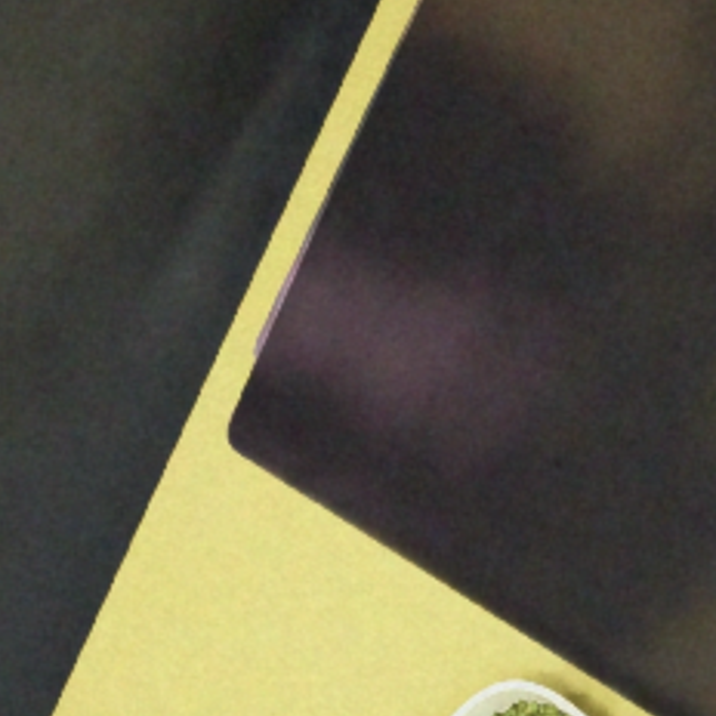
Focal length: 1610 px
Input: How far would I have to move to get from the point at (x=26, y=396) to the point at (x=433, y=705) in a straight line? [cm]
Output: 27.3 cm
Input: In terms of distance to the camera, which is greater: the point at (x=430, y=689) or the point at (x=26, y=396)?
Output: the point at (x=26, y=396)
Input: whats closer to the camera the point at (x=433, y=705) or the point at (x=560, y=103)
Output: the point at (x=560, y=103)
